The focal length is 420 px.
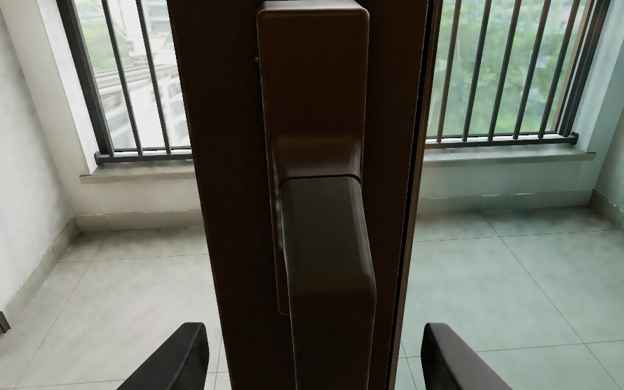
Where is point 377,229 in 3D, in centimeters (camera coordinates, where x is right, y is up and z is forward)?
(2.6, -1.4, 16.6)

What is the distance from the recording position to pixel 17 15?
4.964 ft

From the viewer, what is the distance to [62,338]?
1.435 meters

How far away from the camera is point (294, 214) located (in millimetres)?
107

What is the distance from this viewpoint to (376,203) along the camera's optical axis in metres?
0.160

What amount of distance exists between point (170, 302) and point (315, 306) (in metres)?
1.613

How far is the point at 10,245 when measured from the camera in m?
1.504

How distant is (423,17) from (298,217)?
0.244ft

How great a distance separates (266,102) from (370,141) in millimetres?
45

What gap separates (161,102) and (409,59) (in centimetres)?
185.1

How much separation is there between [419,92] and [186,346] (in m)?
0.110

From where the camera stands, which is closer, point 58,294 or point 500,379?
point 500,379

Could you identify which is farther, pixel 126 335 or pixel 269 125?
pixel 126 335

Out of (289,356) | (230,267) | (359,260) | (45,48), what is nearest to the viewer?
(359,260)

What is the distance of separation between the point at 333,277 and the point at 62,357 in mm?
1592

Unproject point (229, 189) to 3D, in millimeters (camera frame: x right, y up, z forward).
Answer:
(-30, 2, 152)

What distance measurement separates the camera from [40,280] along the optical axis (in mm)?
1654

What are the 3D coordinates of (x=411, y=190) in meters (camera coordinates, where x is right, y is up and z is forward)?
(0.039, 0.002, 0.164)

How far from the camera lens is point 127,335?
1.440 m

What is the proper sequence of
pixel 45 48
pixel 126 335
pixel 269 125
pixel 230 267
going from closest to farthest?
pixel 269 125 → pixel 230 267 → pixel 126 335 → pixel 45 48

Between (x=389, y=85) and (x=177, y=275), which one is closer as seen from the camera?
(x=389, y=85)

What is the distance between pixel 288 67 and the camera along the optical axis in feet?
0.368

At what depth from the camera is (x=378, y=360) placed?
0.206m
